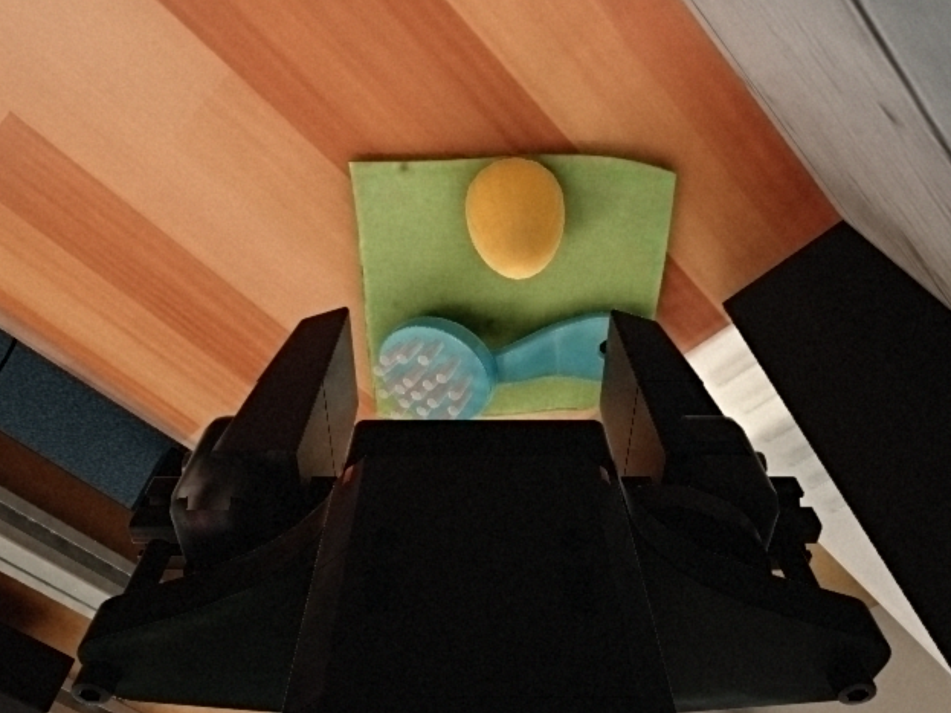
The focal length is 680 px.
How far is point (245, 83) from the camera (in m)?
0.21
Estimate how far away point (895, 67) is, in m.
0.09
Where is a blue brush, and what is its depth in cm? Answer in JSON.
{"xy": [458, 368], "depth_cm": 23.4}
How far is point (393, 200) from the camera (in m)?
0.23
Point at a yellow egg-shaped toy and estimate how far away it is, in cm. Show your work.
Position in the image: (528, 200)
Endpoints: (467, 219), (564, 219)
Span in the image = 564 - 467 = 97 px
Physical span: about 3.0 cm
Distance = focal length * physical span / span in the image = 680 * 3.0 / 97 = 21.0 cm
